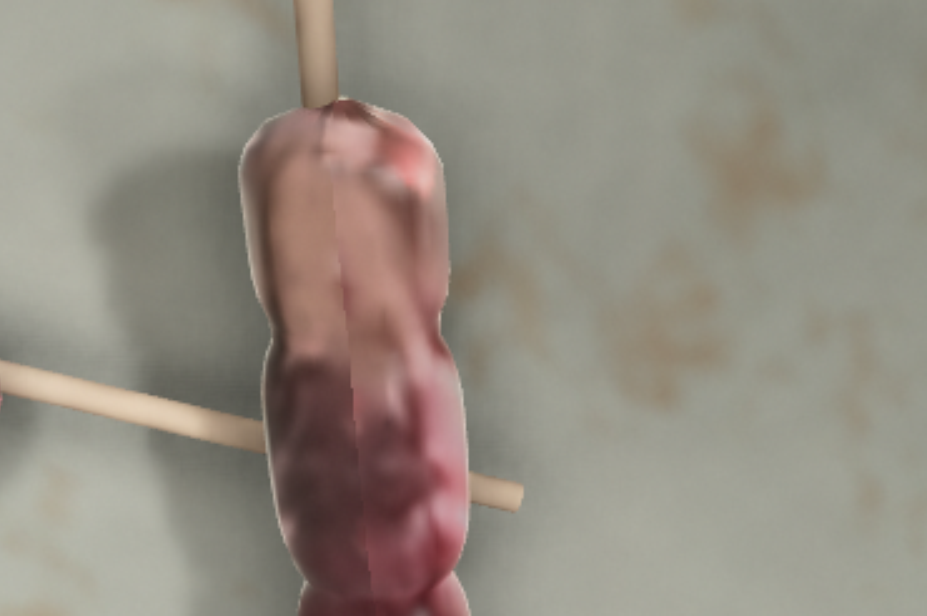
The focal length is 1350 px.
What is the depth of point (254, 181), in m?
0.145
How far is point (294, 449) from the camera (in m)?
0.158
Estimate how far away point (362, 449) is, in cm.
15.5
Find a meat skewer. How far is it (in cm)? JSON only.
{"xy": [329, 284], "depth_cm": 14.6}
